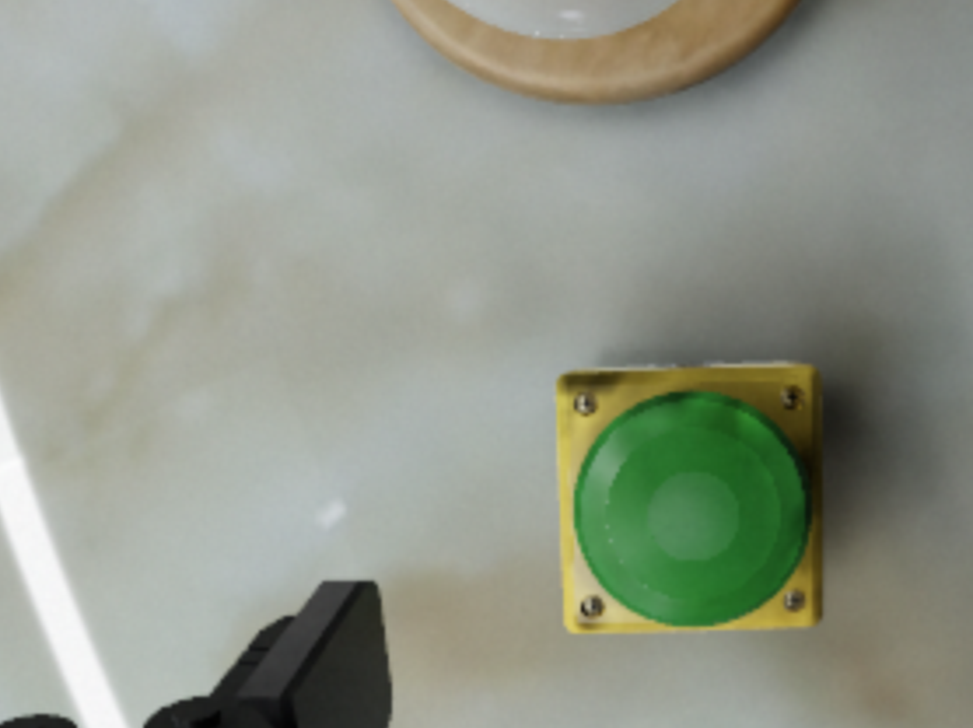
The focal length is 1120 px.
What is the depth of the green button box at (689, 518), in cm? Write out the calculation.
Real span ≈ 6.9 cm
Edges: (689, 364), (689, 630)
Span in the image = 630 - 364 = 266 px
Depth = focal length * real span / span in the image = 1120 * 6.9 / 266 = 29.1 cm
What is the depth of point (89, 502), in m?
0.366
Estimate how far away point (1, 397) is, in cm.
36.3
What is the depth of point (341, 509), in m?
0.364
